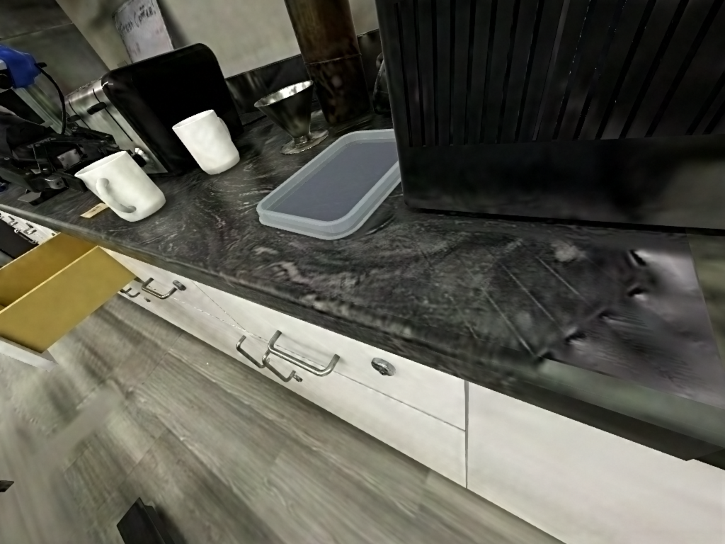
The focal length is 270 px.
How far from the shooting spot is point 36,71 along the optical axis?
423 millimetres

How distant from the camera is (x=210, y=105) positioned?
606 mm

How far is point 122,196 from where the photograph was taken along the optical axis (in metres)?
0.422

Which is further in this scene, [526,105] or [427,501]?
[427,501]

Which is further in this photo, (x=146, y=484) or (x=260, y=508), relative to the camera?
(x=146, y=484)

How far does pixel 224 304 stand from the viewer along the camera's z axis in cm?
41.8

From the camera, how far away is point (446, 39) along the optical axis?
0.148 m

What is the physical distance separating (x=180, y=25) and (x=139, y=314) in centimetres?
172.9

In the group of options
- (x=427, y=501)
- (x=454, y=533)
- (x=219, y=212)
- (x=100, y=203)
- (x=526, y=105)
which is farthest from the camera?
(x=427, y=501)

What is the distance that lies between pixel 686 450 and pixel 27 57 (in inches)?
32.54

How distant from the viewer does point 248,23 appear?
0.695m

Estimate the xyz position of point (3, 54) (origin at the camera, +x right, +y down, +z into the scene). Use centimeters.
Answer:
(-51.7, -31.3, 38.3)

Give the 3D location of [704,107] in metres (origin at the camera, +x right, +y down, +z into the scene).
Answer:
(0.161, -0.077, 0.125)

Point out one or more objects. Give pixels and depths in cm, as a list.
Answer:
- plastic tub lid (360, 168): 35.2 cm
- dark brown canister (329, 52): 44.1 cm
- silver conical vessel (294, 109): 42.9 cm

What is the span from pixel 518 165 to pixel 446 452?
0.463m

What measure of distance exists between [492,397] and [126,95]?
2.377 ft

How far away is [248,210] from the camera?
0.365 metres

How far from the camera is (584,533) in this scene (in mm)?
407
